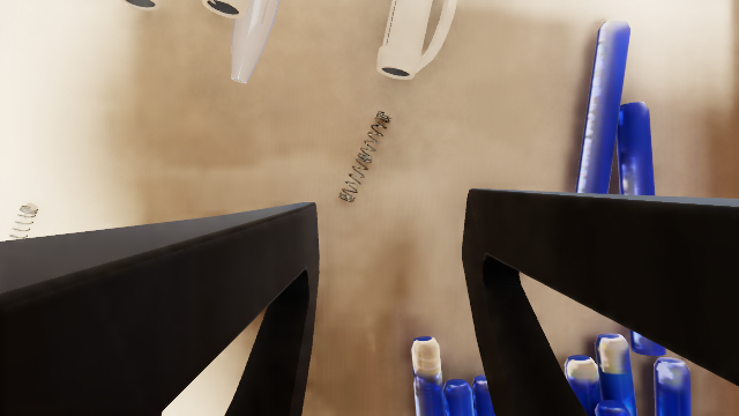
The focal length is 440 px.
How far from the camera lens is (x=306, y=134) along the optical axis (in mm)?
114

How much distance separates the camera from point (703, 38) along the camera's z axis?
4.08 inches

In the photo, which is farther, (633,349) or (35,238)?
(633,349)

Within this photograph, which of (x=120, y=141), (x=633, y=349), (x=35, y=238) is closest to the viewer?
(x=35, y=238)

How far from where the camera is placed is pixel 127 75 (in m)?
0.120

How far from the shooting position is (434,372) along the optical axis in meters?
0.103

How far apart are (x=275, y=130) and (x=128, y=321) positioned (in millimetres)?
97

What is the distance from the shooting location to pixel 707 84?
0.103 meters

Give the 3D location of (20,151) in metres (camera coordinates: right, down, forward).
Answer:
(-0.099, -0.016, 0.124)

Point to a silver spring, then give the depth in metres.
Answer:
[360, 155], 0.108 metres

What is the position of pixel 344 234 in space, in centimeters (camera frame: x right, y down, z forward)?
(-0.6, 0.7, 11.2)

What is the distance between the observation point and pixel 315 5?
11.4cm

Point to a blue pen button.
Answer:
(619, 364)

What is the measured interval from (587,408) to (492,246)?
61mm

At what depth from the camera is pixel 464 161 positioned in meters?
0.109

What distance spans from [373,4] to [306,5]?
0.018m

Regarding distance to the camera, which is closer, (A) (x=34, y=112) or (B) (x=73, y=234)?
(B) (x=73, y=234)

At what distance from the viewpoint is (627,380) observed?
9.8 centimetres

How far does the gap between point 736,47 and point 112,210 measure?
0.530 ft
